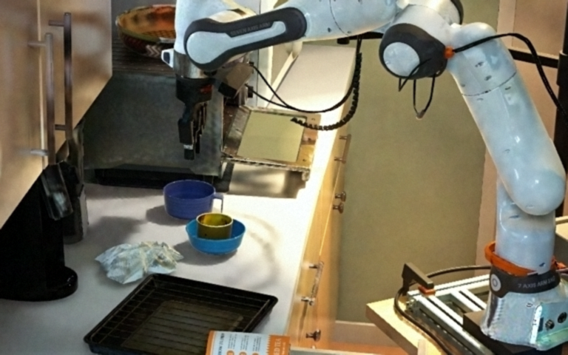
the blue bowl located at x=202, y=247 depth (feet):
9
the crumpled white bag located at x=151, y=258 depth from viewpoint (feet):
9
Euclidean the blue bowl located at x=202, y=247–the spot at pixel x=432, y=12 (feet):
2
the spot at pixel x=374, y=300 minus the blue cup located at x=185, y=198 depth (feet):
5
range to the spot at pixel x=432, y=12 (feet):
9
